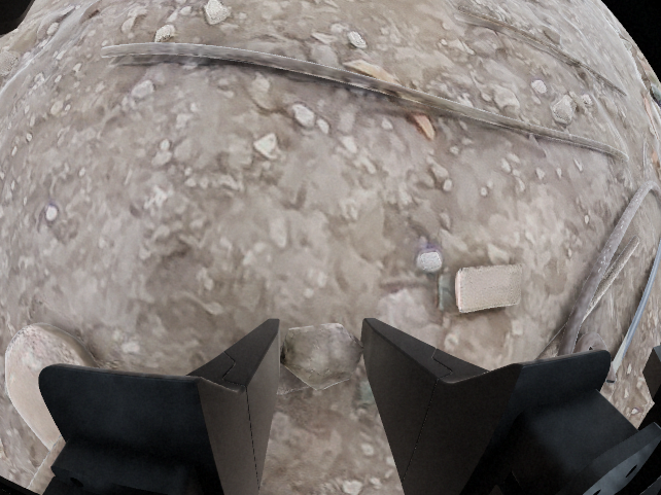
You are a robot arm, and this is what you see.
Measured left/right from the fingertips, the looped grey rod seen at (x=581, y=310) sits 18.2 cm to the right.
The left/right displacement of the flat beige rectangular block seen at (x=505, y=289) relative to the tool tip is 11.6 cm to the right.
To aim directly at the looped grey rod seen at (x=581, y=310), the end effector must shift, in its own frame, down.
